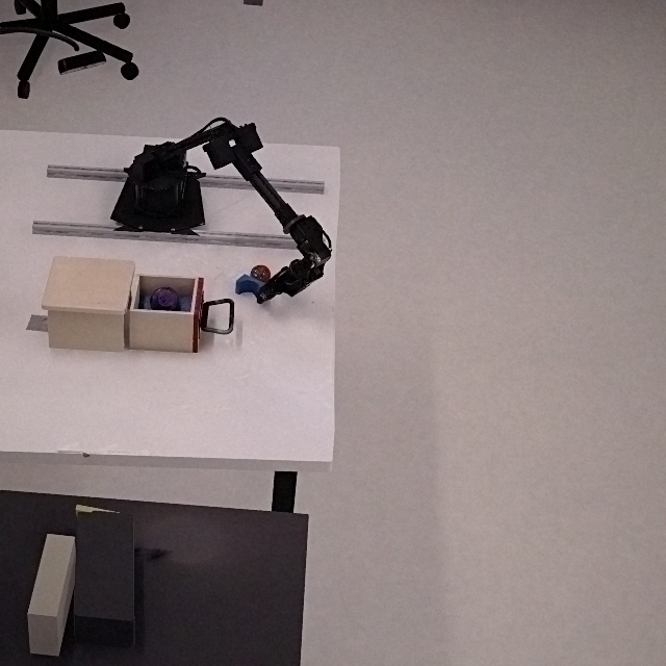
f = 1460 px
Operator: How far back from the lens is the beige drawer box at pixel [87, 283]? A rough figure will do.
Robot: approximately 2.6 meters
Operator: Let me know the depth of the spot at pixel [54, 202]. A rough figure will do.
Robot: approximately 3.0 meters
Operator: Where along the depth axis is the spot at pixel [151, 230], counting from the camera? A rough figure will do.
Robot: approximately 2.9 meters
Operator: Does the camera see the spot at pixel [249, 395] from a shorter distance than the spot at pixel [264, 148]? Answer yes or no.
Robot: yes
